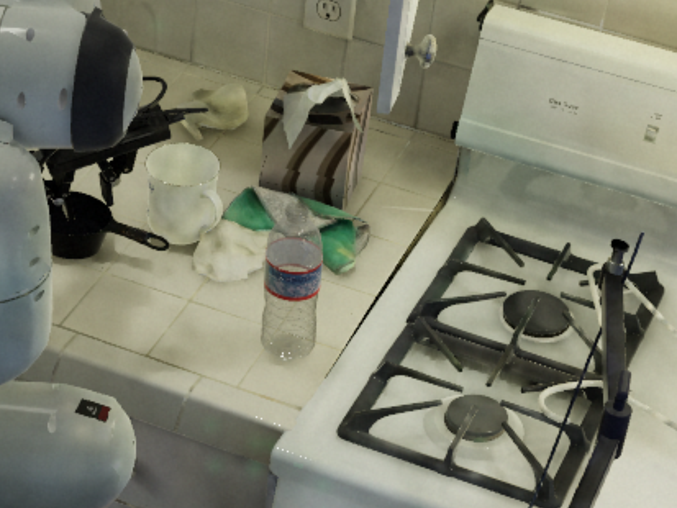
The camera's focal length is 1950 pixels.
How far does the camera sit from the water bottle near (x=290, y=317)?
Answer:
7.1 feet
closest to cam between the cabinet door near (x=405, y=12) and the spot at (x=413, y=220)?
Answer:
The cabinet door near (x=405, y=12)
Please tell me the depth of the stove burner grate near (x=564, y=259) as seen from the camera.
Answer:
7.9 feet
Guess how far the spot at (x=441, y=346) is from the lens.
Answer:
7.3 feet
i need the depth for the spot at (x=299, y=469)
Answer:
6.9 feet
